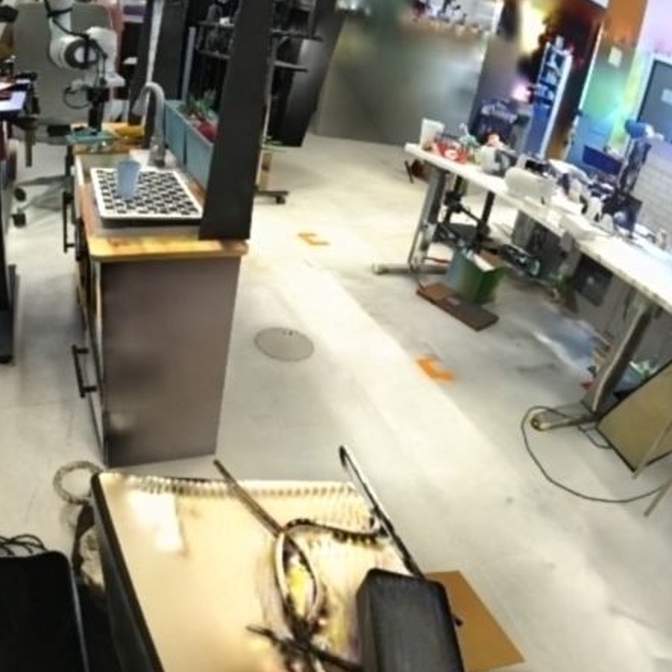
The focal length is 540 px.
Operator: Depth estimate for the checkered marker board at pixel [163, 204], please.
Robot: 0.98 m
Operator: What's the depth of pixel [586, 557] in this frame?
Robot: 1.26 m
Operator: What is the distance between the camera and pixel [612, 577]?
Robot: 1.22 m
